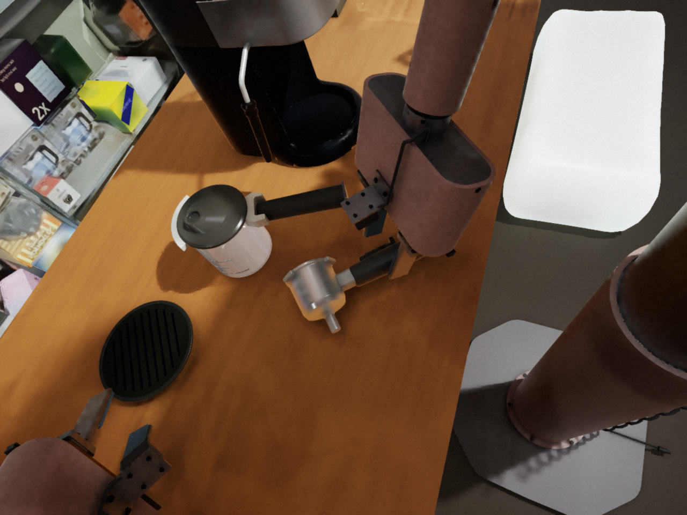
Depth of the lidded carafe near (x=237, y=257) from the viewer? Tell me briefly. Answer: Its depth is about 18.2 inches.
So how far is the lidded carafe near (x=237, y=257) from the black disc near (x=161, y=341)? Tell me briefly. Answer: 5.8 inches or so.
Tell me how far into the scene point (x=253, y=144) sits, measured from the camera. Tell me briefly. Answer: It's 23.0 inches away.
Is it the case that point (x=588, y=367) lies farther from the camera than the black disc near (x=161, y=341)? Return a boolean. Answer: True
Guess how far the metal portafilter near (x=327, y=298) is from the lens. Tell me briefly. Answer: Maybe 16.4 inches.
What is the distance between the camera and point (x=9, y=85)? Tell me briefly. Answer: The camera is 52.8 inches from point (x=9, y=85).
